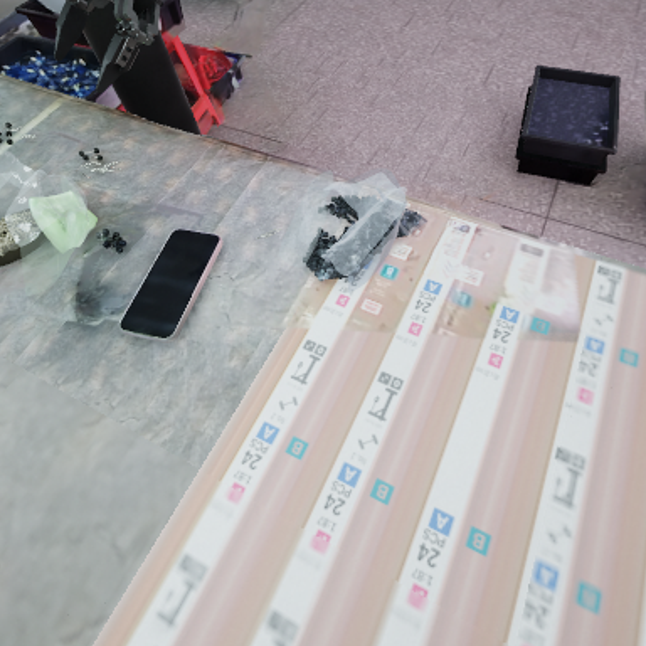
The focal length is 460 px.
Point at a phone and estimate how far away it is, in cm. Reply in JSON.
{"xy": [177, 258], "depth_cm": 61.3}
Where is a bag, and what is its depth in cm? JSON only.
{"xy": [325, 243], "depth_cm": 60.7}
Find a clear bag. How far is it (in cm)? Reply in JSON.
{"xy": [21, 195], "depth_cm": 58.0}
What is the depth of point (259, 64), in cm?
222.7
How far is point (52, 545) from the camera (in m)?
0.442
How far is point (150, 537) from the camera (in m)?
0.440
